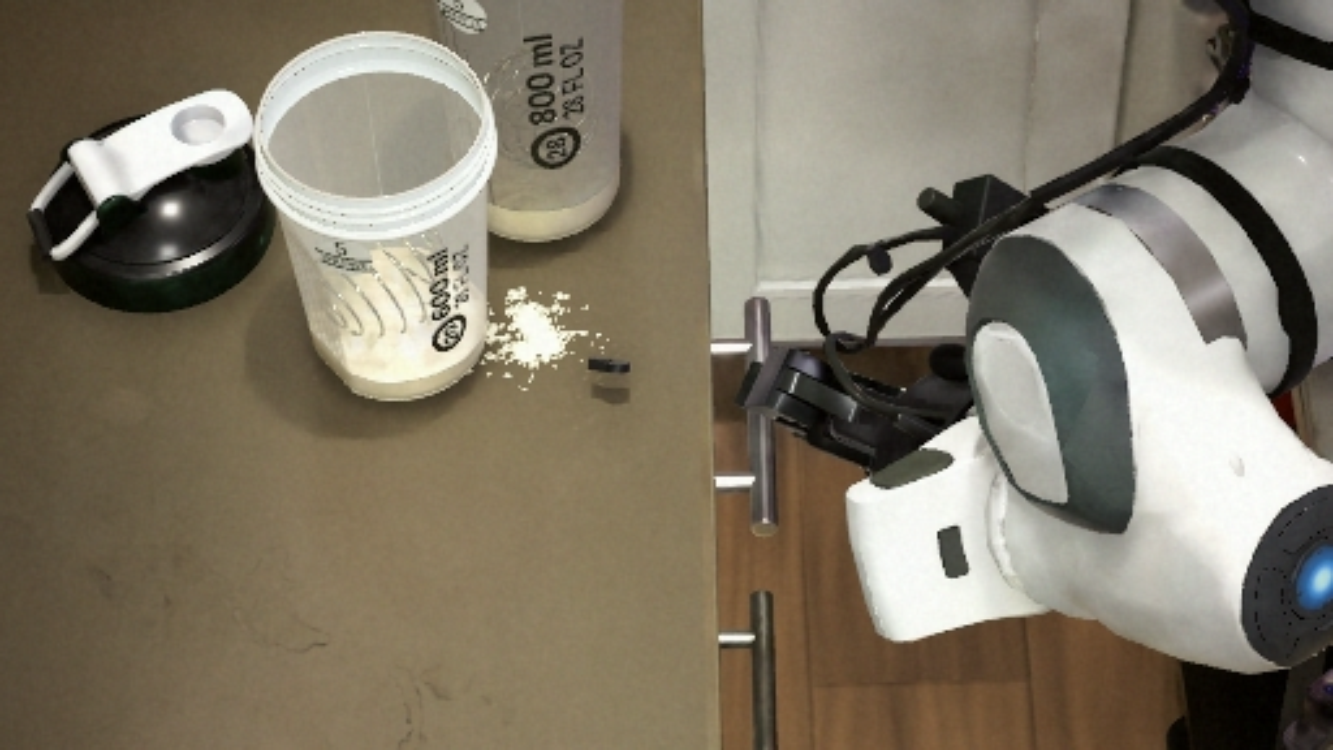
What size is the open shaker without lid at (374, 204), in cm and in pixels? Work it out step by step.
Actual size ≈ 14.9 cm
Edges: (374, 31), (374, 398)
Size in the image = 398 - 31 = 367 px
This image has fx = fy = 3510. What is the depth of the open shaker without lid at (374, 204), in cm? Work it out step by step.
Distance = focal length · actual size / size in the image = 3510 · 14.9 / 367 = 142.5 cm
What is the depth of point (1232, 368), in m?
1.232
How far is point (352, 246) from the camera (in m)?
1.330
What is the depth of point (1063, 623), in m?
2.465
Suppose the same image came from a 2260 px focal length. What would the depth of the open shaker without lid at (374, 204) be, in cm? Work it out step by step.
Distance = focal length · actual size / size in the image = 2260 · 14.9 / 367 = 91.8 cm
